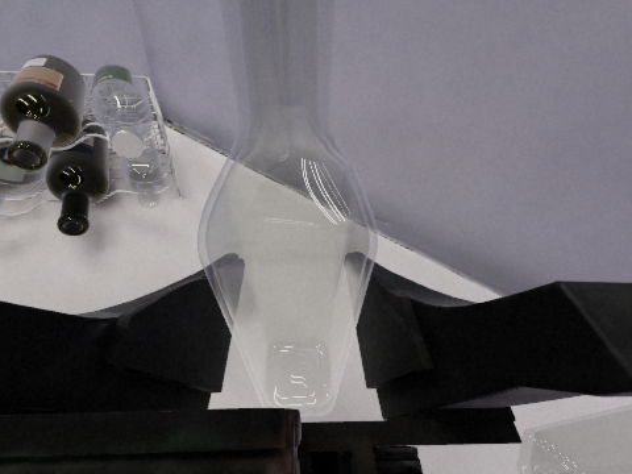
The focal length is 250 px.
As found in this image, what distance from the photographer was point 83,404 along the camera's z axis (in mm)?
43

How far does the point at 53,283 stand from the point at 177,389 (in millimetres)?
374

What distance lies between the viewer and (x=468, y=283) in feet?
1.45

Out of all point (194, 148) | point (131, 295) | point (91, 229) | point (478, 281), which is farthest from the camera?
point (194, 148)

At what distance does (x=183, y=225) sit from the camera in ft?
1.36

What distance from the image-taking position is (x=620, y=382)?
0.094ft

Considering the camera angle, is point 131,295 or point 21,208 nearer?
point 131,295

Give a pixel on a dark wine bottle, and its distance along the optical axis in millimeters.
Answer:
[48,95], 292 millimeters

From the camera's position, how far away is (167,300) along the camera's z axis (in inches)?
2.57

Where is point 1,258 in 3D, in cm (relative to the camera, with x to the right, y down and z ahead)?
(-42.7, 2.9, 31.2)

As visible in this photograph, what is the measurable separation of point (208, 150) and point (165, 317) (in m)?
0.64

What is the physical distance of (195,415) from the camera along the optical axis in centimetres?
2.2

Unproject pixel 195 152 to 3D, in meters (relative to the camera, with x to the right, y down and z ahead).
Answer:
(-0.302, -0.209, 0.593)

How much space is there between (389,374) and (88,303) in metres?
0.38

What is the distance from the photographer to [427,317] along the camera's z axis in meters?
0.07

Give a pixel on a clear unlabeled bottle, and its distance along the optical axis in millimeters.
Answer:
(283,178), 65 millimeters

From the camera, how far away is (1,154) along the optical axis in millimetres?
328

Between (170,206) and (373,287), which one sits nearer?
(373,287)

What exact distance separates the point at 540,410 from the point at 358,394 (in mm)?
225
